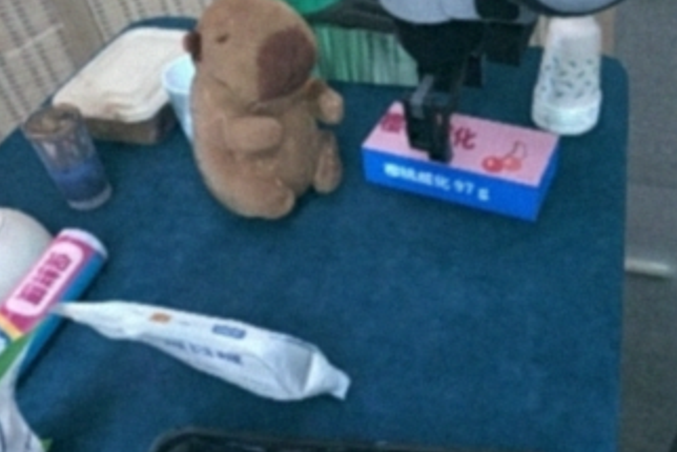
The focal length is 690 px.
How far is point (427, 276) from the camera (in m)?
0.618
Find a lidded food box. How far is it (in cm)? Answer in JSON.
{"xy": [146, 133], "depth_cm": 75.4}
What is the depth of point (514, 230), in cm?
65.6
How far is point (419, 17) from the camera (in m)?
0.487
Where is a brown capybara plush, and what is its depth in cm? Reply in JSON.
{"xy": [247, 47], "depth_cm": 56.3}
